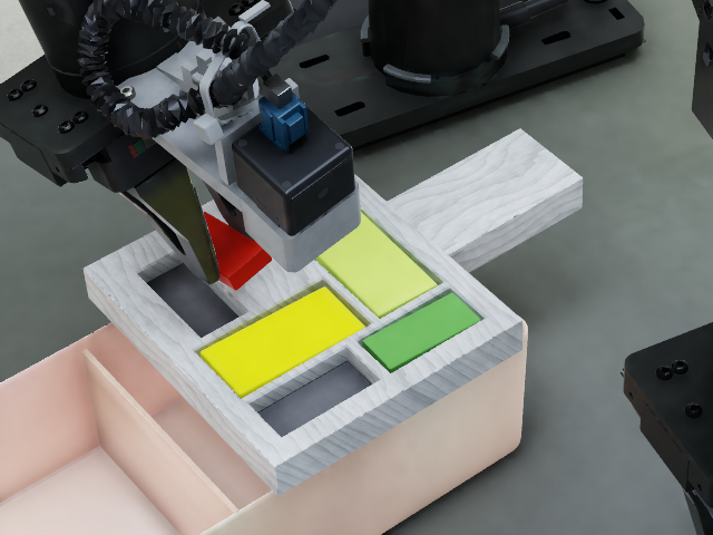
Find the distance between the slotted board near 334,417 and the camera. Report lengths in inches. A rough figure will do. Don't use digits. Thirty-two inches.
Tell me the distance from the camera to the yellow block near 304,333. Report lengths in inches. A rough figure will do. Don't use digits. Thirty-three inches.
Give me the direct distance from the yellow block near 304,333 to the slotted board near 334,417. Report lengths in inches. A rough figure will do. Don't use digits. Two inches.
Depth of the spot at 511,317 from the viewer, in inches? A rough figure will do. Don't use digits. Thirty-three inches.
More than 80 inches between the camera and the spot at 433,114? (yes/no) No.
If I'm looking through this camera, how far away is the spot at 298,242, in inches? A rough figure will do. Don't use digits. Twenty-eight inches.
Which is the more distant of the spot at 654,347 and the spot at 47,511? The spot at 47,511.
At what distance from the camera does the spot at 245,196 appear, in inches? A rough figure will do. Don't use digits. Twenty-nine inches.
